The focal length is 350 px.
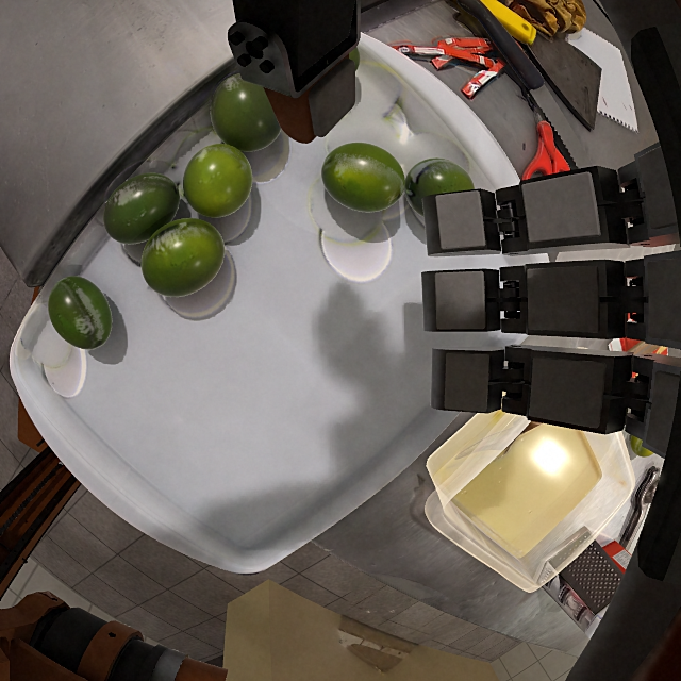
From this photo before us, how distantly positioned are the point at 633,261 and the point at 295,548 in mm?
332

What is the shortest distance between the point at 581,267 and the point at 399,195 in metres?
0.138

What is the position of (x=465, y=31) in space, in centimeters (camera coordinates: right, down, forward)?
(12.1, -29.8, 22.8)

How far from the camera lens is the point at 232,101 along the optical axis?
0.581 feet

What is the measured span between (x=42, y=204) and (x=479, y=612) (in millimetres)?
729

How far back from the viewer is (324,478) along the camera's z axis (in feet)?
0.970

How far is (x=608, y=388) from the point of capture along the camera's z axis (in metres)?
0.106

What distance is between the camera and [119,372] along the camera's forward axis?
247 millimetres

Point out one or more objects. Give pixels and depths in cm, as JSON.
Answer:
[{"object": "white toothed scraper", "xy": [617, 101], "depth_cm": 26.2}]

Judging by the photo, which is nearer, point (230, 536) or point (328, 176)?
point (328, 176)

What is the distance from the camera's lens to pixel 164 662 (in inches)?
4.96

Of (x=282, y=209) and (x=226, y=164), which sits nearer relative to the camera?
(x=226, y=164)

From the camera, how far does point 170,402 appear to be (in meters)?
0.259

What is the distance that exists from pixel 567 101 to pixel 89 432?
1.905 feet

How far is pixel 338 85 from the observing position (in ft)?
0.300

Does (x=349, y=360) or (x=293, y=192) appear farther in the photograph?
(x=349, y=360)

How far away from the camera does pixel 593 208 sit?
10.2 cm

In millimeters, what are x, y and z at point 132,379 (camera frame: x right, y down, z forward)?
(-170, 32, 250)
